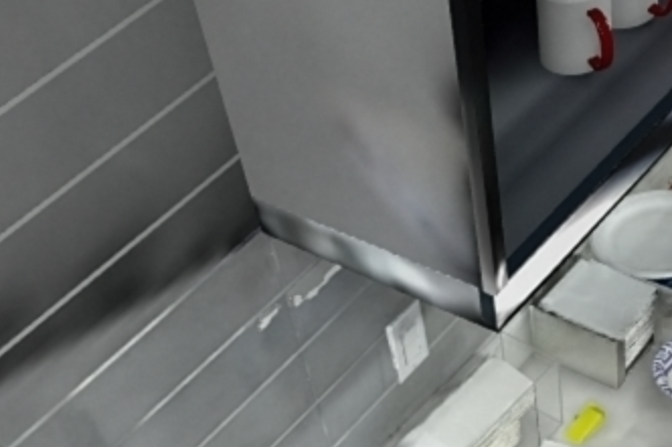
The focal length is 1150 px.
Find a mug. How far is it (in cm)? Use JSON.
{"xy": [573, 45], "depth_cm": 130.5}
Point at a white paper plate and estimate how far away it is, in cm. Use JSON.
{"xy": [670, 233], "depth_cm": 194.5}
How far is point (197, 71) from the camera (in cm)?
116.4
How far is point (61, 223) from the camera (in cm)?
110.8
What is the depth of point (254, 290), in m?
1.366
